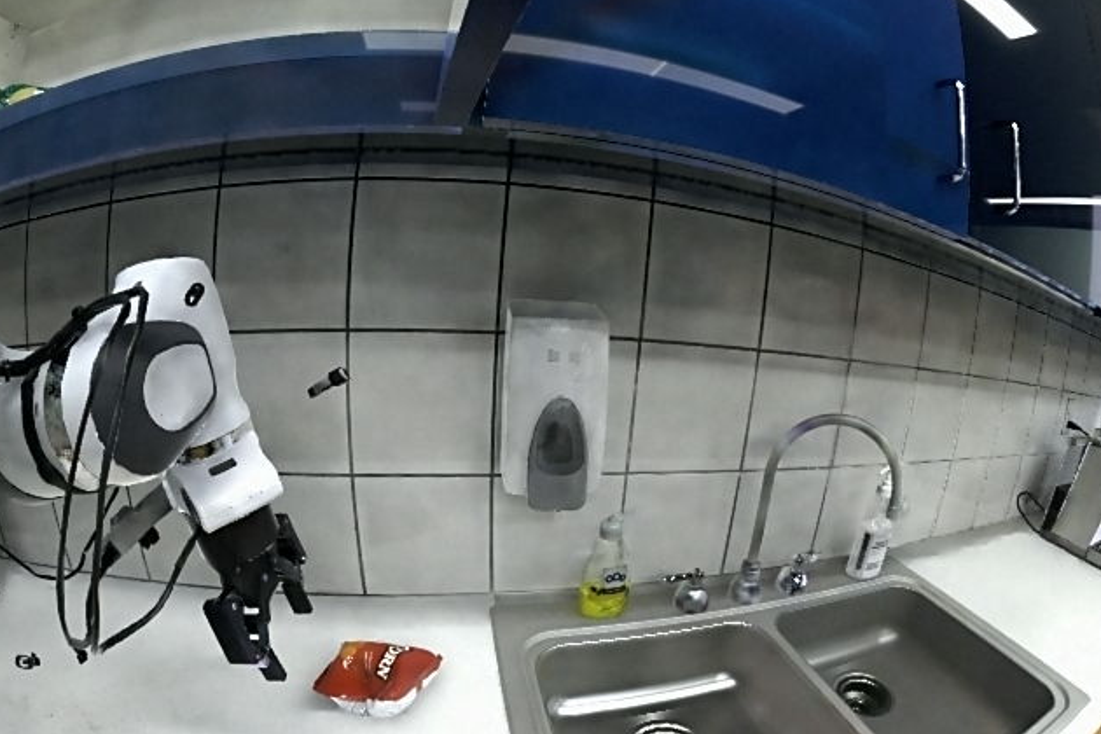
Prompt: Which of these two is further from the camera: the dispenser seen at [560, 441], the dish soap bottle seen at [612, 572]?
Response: The dish soap bottle

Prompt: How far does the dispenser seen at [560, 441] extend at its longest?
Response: 6.0 in

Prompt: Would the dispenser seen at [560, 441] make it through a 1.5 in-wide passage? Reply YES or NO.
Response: NO

